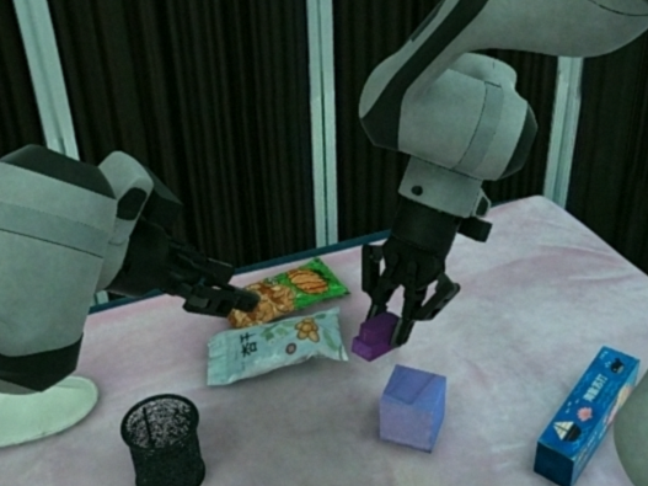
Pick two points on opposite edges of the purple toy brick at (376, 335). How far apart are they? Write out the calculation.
Physical span: about 5.7 cm
Opposite edges: (351, 349), (394, 327)
Span in pixels = sqrt((394 - 351)^2 + (349 - 327)^2) = 48 px
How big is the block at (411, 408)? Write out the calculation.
Physical span: about 9.8 cm
Opposite edges: (402, 446), (421, 370)
Span in pixels = sqrt((421 - 402)^2 + (446 - 370)^2) = 78 px
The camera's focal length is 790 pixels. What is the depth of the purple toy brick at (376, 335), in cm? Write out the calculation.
Depth = focal length * physical span / span in pixels = 790 * 5.7 / 48 = 93.8 cm
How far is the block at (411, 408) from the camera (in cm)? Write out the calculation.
Depth = focal length * physical span / span in pixels = 790 * 9.8 / 78 = 99.3 cm
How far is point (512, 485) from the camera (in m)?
0.942
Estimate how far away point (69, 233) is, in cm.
56.9
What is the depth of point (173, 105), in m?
1.460
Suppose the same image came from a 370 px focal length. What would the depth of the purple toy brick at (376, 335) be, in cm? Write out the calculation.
Depth = focal length * physical span / span in pixels = 370 * 5.7 / 48 = 43.9 cm
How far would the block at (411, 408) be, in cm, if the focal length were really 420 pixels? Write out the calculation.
Depth = focal length * physical span / span in pixels = 420 * 9.8 / 78 = 52.8 cm
